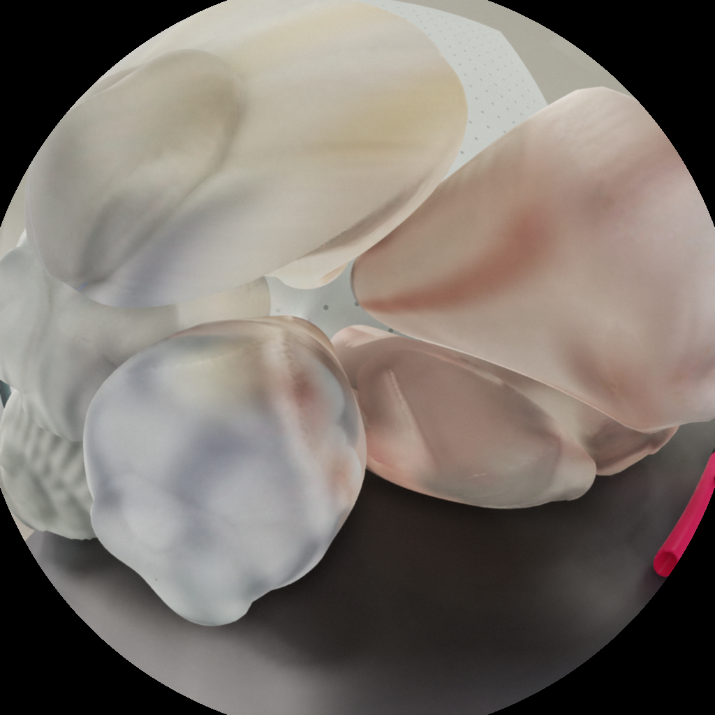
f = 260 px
As far as I can tell, pixel column 354, row 401 is 69 millimeters from the camera.
In this image, the depth of pixel column 590, row 342 is roughly 21 millimeters.
In this image, the depth of pixel column 176, row 142 is roughly 16 millimeters.
The estimated depth of pixel column 496, row 431 from the camera is 54 millimeters.
Between pixel column 445, row 392 and pixel column 301, row 114, the lens is nearest to pixel column 301, row 114.
Pixel column 584, row 496 sits 58 millimeters from the camera.
